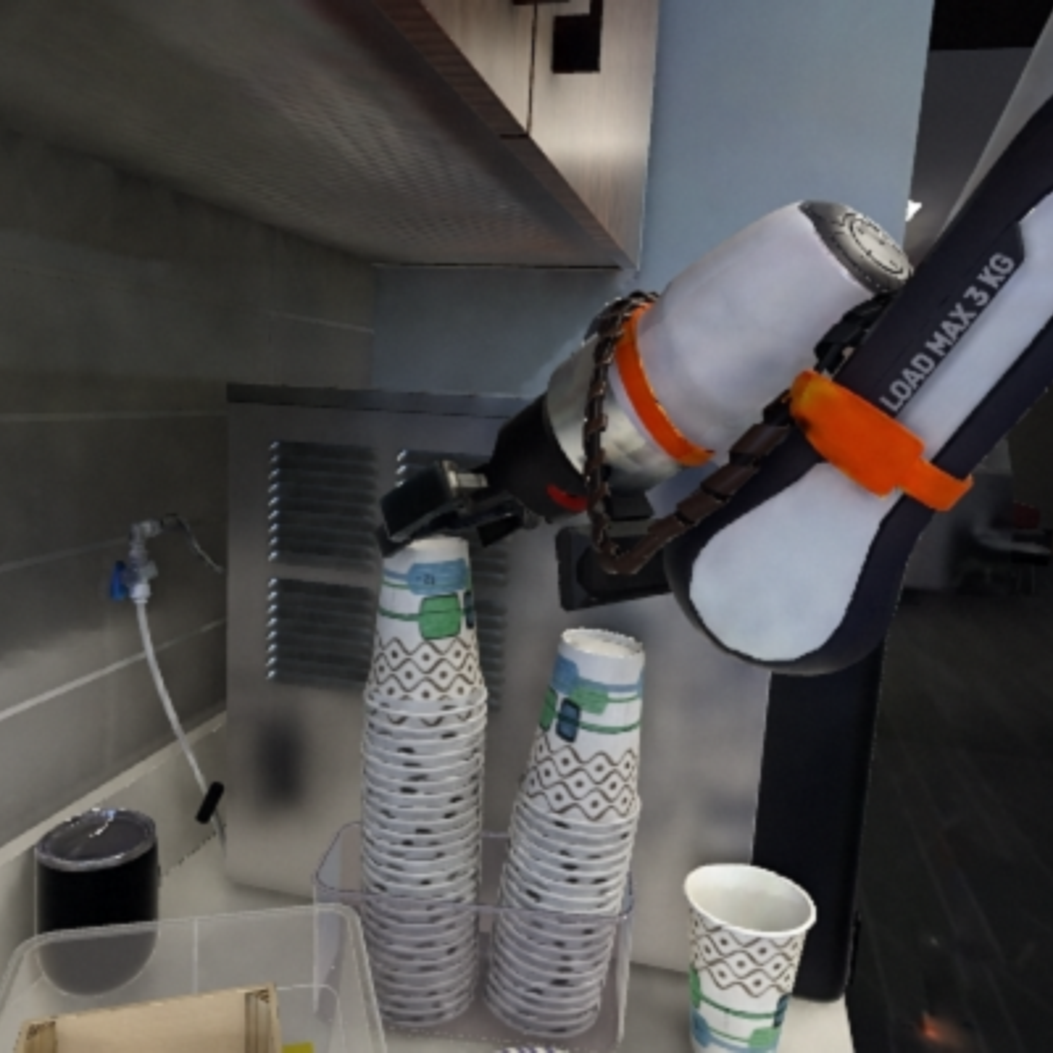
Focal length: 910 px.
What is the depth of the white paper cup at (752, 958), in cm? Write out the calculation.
Physical size ≈ 7.2 cm
Edge pixels: (689, 958), (799, 958)
Size in pixels = 799 - 689 = 110 px
Depth = focal length · physical size / size in pixels = 910 · 7.2 / 110 = 59.6 cm
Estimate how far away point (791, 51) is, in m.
1.04
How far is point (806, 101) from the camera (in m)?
1.04
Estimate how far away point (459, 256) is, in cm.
109.1
